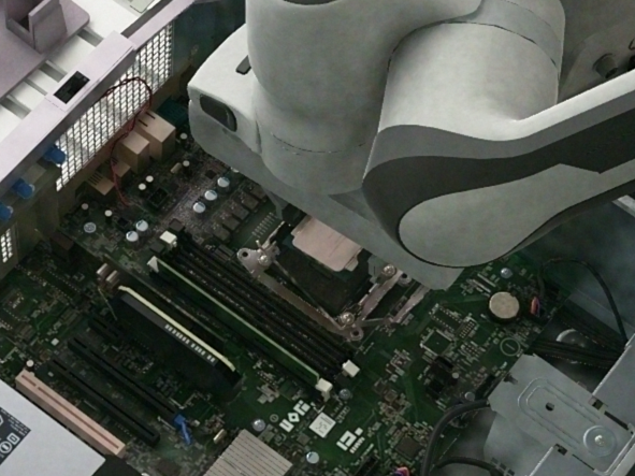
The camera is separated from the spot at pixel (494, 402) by 1.3 m.
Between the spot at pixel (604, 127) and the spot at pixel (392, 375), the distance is 0.4 m.
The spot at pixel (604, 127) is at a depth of 1.0 m.
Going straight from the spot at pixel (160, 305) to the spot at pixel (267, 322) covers 0.1 m.
